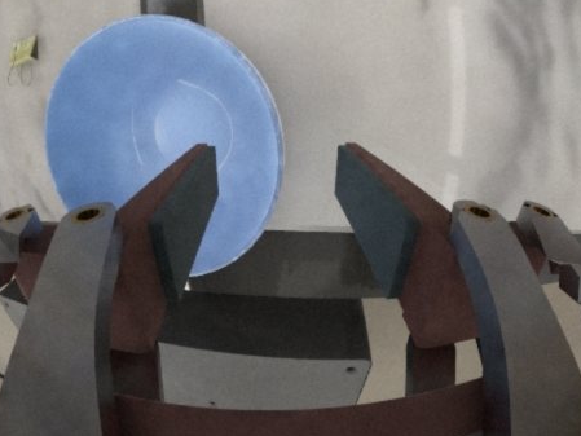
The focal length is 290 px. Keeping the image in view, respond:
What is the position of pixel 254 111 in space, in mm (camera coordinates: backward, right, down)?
(-175, -22, -67)

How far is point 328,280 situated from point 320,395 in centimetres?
15.7

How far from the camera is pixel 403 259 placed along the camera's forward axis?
55 millimetres

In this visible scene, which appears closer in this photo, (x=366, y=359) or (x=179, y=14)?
(x=179, y=14)

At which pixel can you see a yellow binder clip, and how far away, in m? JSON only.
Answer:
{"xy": [18, 58], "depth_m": 0.157}

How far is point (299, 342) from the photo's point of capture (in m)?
0.285

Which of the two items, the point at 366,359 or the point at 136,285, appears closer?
the point at 136,285

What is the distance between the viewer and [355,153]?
9.3cm

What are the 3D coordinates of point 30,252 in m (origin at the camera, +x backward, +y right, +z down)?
(-0.034, -0.042, 0.006)

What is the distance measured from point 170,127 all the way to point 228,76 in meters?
0.061

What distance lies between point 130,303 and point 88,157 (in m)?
0.181

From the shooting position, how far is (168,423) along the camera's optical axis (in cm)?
1.8

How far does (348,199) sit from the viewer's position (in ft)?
0.302

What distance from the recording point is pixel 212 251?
6.93 inches

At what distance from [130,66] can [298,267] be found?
20.3 cm

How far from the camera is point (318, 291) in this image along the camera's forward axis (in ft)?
0.858

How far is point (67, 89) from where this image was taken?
0.126 metres

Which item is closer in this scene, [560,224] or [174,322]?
[560,224]
